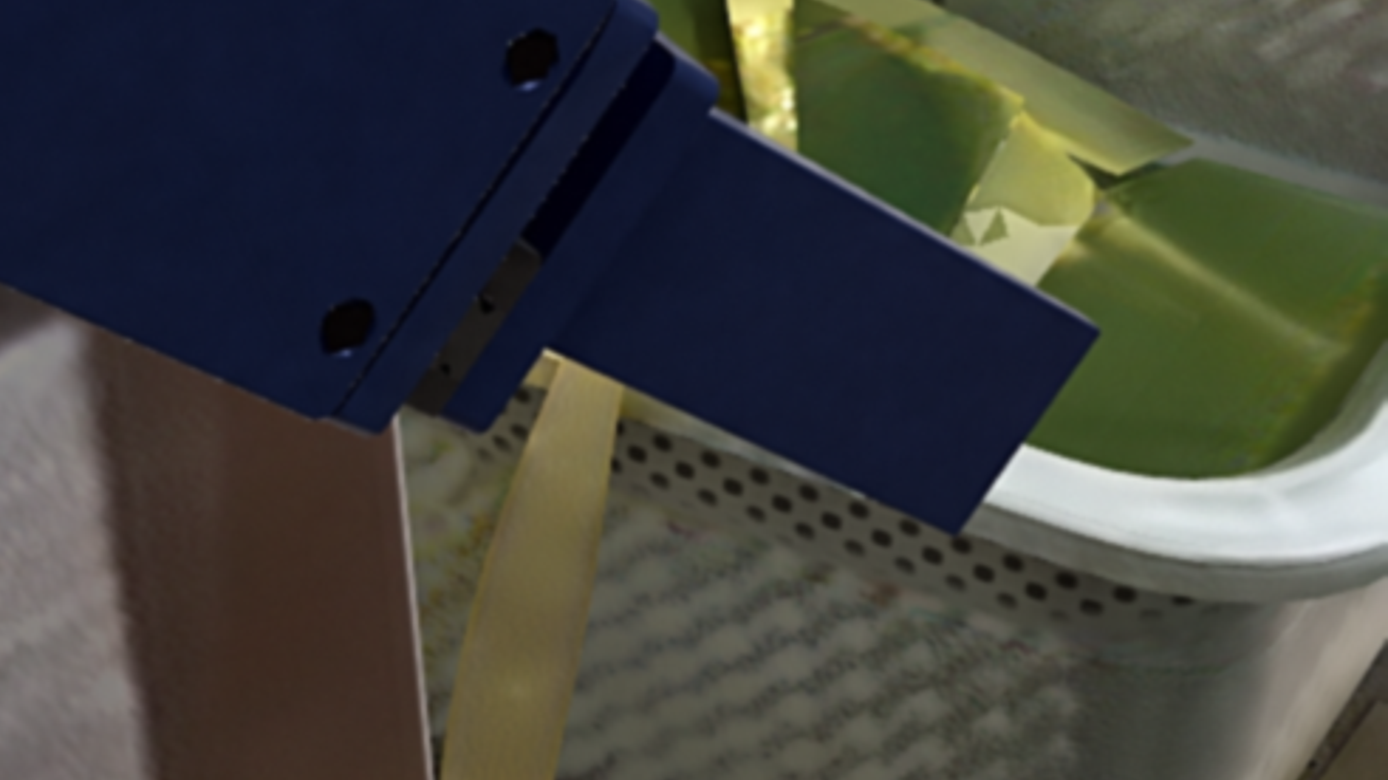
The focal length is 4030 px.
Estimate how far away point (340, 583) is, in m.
0.643
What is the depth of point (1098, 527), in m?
0.713
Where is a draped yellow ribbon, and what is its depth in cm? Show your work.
Location: (521, 722)
Edges: (469, 621), (582, 639)
Span in pixels = sqrt((582 - 469)^2 + (639 - 621)^2) = 114 px
Physical span: about 2.1 cm
Distance from the camera = focal length * physical span / span in pixels = 4030 * 2.1 / 114 = 74.2 cm
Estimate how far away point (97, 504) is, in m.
0.628
